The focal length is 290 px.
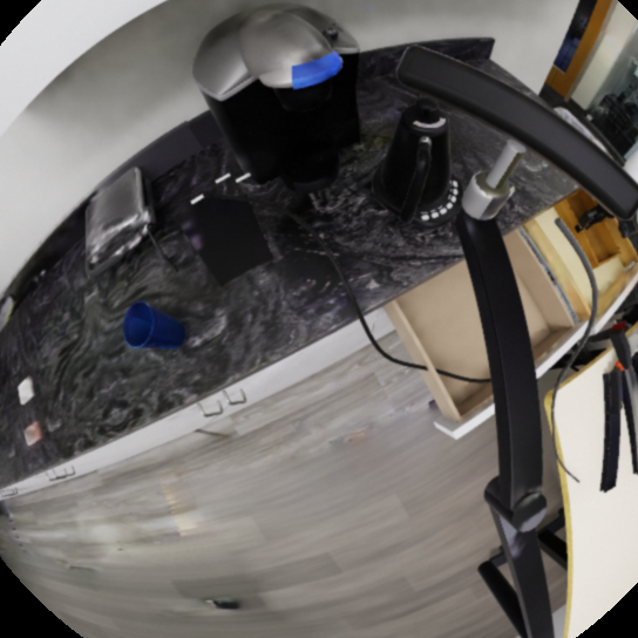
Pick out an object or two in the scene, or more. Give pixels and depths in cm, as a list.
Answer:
- black gooseneck kettle (421, 158): 34.5 cm
- blue cup (142, 330): 47.7 cm

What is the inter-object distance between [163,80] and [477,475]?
1.93 m

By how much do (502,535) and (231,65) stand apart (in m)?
0.68

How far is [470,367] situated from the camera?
0.62 meters

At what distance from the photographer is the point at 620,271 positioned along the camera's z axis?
21.82 inches

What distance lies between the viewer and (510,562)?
0.16 meters

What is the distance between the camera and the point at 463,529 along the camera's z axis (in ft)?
3.64

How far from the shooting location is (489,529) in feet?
3.55

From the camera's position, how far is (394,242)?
520 mm

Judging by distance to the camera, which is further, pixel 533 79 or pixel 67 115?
pixel 533 79

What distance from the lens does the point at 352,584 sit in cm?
111.8

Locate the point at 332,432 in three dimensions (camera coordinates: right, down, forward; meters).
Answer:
(0.062, 0.552, 1.327)

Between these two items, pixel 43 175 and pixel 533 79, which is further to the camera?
pixel 533 79

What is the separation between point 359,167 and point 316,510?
4.880 ft

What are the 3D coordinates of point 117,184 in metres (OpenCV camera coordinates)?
(-0.522, -0.333, 0.554)

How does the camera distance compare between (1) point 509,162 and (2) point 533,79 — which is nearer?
(1) point 509,162

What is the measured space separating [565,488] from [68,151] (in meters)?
1.35

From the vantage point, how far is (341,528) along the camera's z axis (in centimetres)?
121.1
